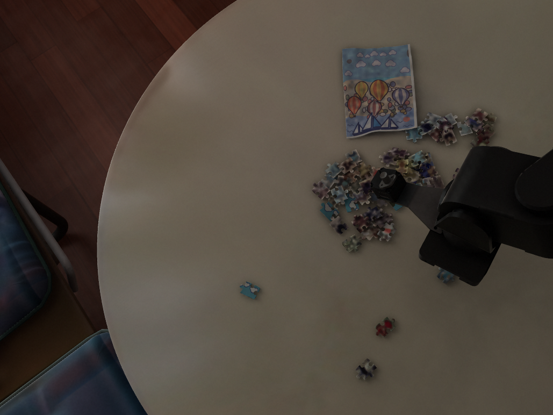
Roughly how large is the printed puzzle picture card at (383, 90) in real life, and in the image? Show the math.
Actual size ≈ 9.4 cm
Edges: (344, 93), (414, 89)
Size in pixels = sqrt((414 - 344)^2 + (93 - 89)^2) = 70 px
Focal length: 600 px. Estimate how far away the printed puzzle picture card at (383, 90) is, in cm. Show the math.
Depth = focal length * actual size / size in pixels = 600 * 9.4 / 70 = 80.6 cm
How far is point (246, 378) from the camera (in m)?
0.691
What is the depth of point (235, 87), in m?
0.820
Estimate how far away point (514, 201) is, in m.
0.464
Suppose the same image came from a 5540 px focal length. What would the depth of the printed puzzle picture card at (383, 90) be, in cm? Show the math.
Depth = focal length * actual size / size in pixels = 5540 * 9.4 / 70 = 743.9 cm
